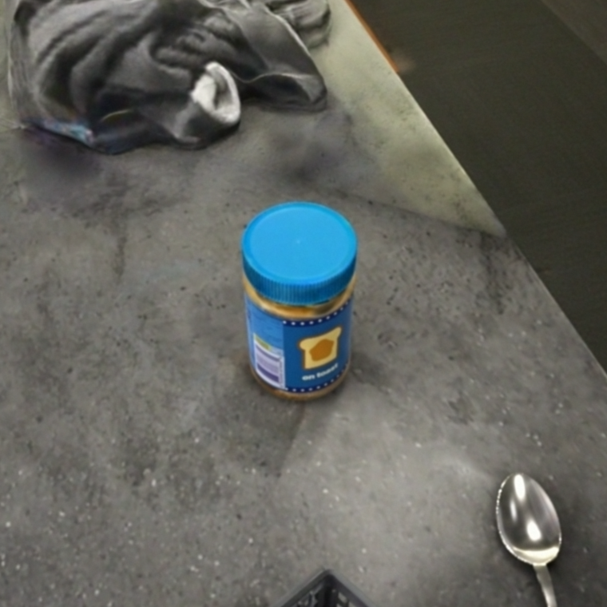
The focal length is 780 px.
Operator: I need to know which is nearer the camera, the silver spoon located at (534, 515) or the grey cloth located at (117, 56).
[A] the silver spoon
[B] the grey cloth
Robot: A
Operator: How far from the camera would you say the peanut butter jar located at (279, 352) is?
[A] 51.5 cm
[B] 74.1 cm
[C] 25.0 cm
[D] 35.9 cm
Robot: A
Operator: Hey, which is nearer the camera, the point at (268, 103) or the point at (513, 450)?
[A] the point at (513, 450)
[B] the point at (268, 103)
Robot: A
